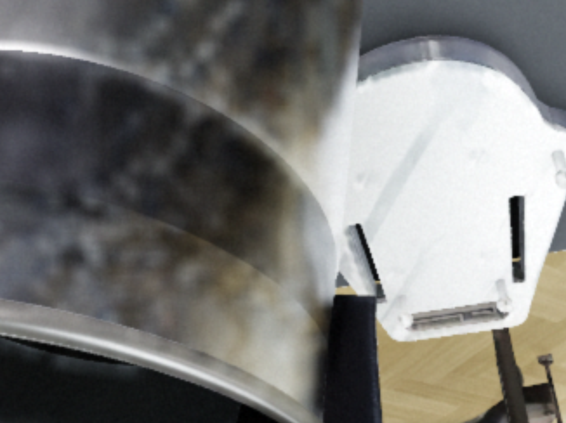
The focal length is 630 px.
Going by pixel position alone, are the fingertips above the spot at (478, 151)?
no
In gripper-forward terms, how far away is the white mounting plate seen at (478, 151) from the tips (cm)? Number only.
27.3
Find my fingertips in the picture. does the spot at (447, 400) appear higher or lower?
lower
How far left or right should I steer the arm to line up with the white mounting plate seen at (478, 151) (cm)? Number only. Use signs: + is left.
-8.0
